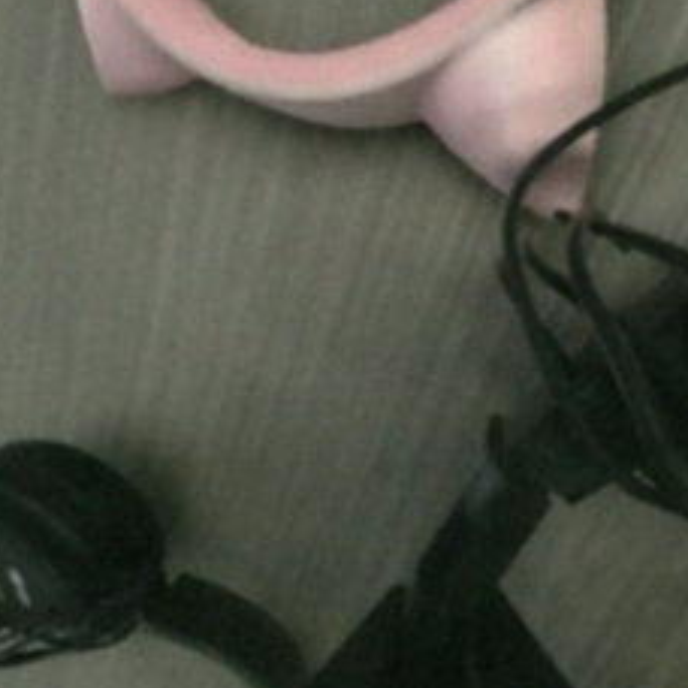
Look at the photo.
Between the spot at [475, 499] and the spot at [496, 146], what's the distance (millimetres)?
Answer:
About 86 mm.
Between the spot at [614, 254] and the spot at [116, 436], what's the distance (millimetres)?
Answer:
About 208 mm.
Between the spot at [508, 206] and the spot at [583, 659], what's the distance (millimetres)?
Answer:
About 137 mm.
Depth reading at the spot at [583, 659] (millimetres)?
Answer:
About 113 mm.
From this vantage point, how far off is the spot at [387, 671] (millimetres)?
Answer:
About 66 mm.
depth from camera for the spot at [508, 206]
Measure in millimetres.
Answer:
About 73 mm.
